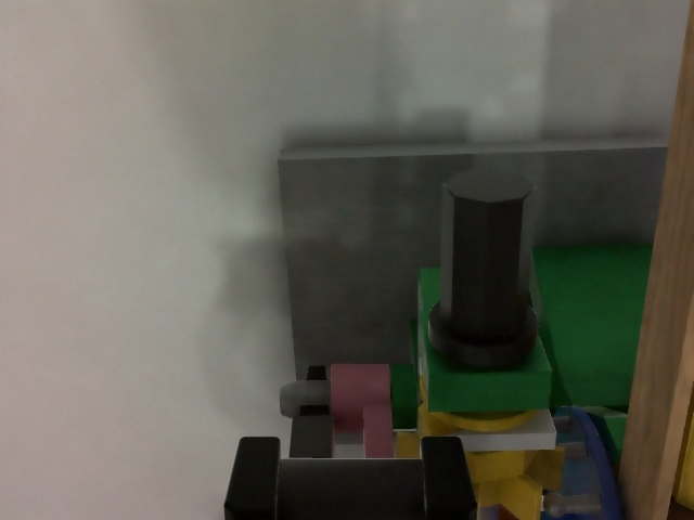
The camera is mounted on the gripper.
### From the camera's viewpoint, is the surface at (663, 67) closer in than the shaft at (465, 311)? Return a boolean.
false

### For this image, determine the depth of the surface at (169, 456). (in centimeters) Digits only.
31.0

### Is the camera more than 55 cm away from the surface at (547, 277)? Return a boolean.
false

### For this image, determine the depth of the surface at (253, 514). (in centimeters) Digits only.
12.0

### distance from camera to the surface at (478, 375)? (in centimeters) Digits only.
15.4

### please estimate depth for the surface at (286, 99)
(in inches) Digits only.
9.5

